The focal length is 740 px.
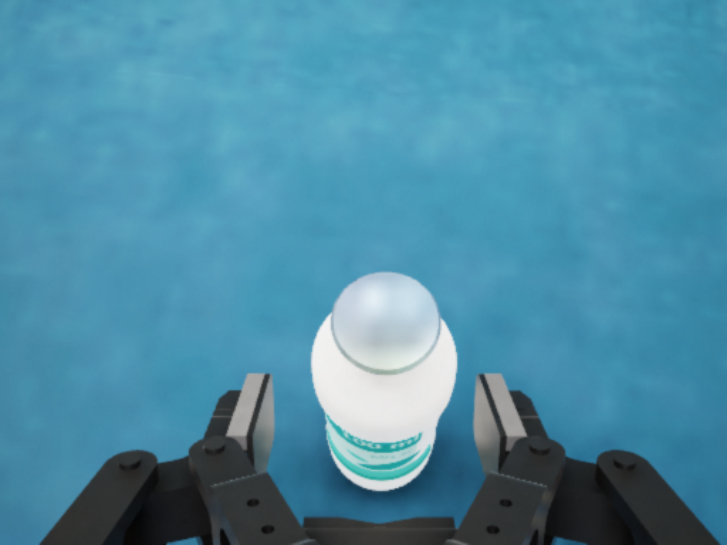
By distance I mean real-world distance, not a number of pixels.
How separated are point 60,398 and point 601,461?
20.3cm

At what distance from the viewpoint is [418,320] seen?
0.541 ft

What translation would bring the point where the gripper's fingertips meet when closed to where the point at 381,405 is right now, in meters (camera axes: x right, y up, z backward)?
(0.001, 0.008, 0.044)

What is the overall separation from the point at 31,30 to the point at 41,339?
0.545ft

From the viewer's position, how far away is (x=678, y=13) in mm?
363

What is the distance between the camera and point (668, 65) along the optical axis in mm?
349

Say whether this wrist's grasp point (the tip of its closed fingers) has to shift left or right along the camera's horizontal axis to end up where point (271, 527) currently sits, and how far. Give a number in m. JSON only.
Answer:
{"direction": "left", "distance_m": 0.020}

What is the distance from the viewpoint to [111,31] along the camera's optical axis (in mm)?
361

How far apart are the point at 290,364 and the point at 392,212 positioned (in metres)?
0.079

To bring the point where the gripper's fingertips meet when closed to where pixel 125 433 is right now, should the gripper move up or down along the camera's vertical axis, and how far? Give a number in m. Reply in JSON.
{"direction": "down", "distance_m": 0.021}

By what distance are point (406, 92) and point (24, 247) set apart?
0.594 ft

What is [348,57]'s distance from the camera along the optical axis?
1.157 feet

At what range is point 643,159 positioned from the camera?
1.068ft

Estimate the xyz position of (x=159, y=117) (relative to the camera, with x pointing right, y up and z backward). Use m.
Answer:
(-0.093, 0.071, -0.338)

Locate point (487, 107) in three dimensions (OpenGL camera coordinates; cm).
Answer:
(5.7, 7.6, -33.9)

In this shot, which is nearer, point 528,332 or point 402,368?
point 402,368

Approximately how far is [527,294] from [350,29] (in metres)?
0.160

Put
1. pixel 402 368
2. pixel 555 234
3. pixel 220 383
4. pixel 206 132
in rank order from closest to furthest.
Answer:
pixel 402 368 → pixel 220 383 → pixel 555 234 → pixel 206 132

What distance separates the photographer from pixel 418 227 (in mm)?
311

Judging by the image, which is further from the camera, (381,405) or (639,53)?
(639,53)

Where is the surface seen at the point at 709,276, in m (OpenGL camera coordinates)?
(0.141, -0.001, -0.300)

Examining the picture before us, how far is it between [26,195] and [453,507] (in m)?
0.221

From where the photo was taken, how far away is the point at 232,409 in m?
0.202

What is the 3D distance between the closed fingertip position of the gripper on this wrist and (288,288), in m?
0.094

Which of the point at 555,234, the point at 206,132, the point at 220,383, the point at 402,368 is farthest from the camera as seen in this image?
the point at 206,132

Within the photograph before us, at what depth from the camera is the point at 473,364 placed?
0.285 m

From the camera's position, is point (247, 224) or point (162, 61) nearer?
point (247, 224)
